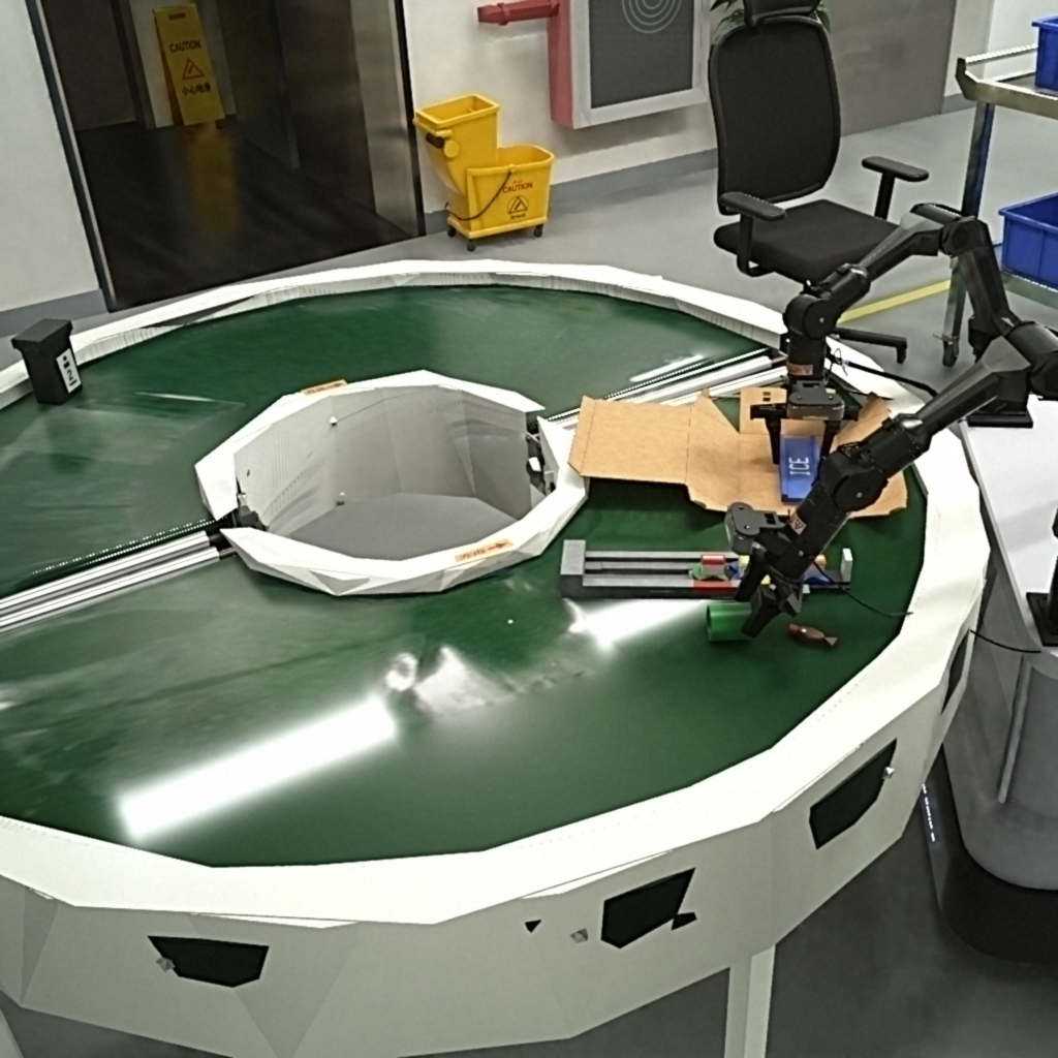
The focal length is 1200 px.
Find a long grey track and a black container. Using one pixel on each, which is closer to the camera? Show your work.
Long grey track: pixel (674, 571), depth ≈ 169.2 cm
Black container: pixel (57, 351), depth ≈ 222.3 cm
Depths: 169.2 < 222.3
Closer: long grey track
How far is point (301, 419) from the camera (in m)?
2.12
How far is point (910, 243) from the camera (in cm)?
179.8
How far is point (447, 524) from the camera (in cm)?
334.9
